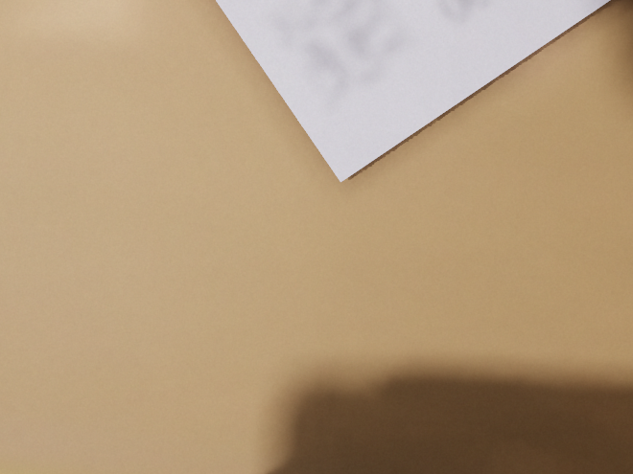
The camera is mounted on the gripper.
### Range to the point at <365, 108> in m? Leave out the unit.
0.092

### what is distance of the point at <621, 190> to the camera
(in m) Leave out the unit.
0.092

### For the log: distance between the point at <365, 108> and the point at <354, 370> in m? Leave out the unit.
0.034

### Estimate the distance from the camera to the point at <302, 81>. (in m) Leave out the unit.
0.092

